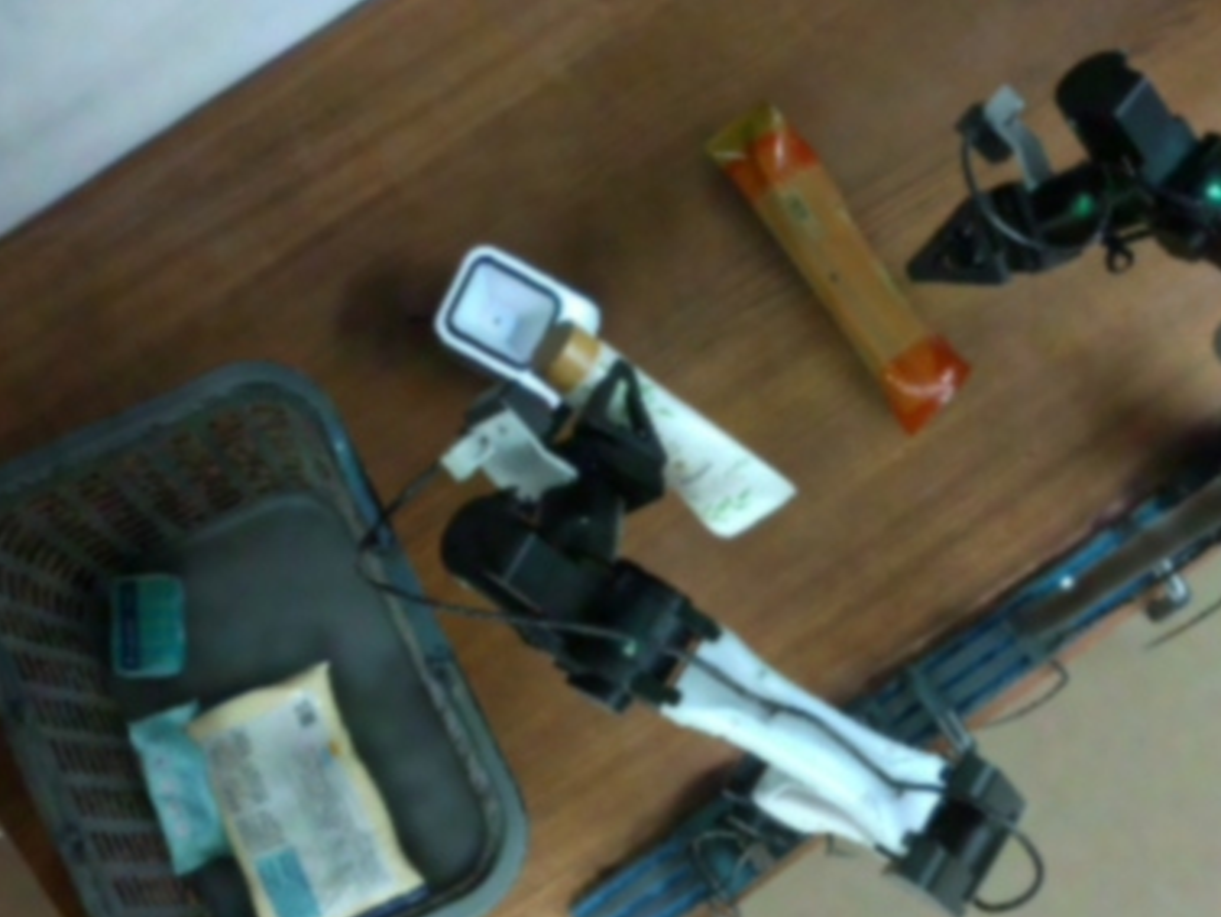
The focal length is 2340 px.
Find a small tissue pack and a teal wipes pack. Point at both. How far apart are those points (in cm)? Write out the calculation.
Small tissue pack: pixel (150, 614), depth ≈ 186.7 cm
Teal wipes pack: pixel (179, 759), depth ≈ 182.4 cm
Offset across the image ≈ 11.9 cm
Depth offset = 186.7 − 182.4 = 4.3 cm
Distance = √(offset across the image² + depth offset²) = √(11.9² + 4.3²) = 12.7 cm
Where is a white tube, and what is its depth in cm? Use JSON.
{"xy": [746, 490], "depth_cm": 167.2}
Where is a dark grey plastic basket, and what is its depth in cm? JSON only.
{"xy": [406, 685], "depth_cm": 189.6}
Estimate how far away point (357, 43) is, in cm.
199.7
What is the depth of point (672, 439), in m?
1.629
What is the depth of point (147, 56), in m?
1.850
